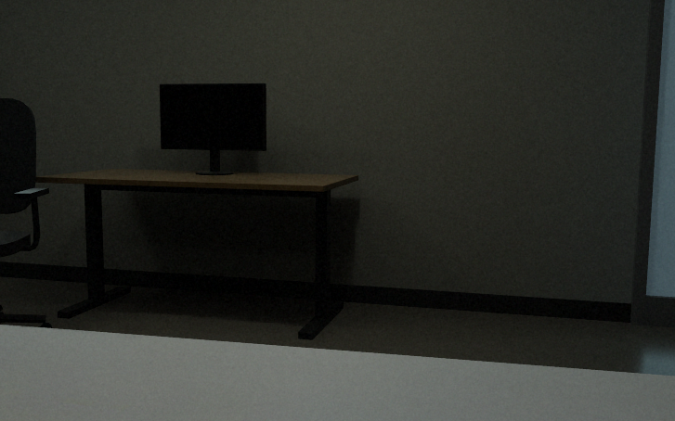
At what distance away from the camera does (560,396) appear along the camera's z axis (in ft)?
2.251

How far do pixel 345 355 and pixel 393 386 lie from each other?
104 mm

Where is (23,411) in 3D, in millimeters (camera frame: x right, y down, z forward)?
(-284, 182, 639)

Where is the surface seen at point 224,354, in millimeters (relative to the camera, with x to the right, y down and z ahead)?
(-128, 164, 800)

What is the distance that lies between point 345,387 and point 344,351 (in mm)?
110

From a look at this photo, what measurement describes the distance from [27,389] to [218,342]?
0.732ft

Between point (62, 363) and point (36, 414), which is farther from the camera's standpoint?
point (62, 363)

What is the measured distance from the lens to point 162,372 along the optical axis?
29.22 inches

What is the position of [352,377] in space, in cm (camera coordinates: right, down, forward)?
(1.5, 17.3, 73.1)

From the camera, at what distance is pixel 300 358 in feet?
2.592

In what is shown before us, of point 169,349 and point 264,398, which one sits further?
point 169,349

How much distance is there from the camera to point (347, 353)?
0.808m

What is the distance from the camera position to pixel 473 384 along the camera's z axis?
0.716 m

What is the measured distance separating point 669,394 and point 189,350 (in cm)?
51.1

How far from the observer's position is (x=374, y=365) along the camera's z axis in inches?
30.24

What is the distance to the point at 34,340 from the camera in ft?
2.772

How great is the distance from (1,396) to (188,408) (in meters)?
0.185

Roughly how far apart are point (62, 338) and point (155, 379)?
0.198 m

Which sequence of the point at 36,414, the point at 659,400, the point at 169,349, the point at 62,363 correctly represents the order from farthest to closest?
the point at 169,349
the point at 62,363
the point at 659,400
the point at 36,414

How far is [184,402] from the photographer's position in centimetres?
66.1

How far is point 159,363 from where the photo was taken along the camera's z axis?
771 millimetres

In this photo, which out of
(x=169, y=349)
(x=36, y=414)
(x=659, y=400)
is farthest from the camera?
(x=169, y=349)

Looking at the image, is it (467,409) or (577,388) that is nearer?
(467,409)
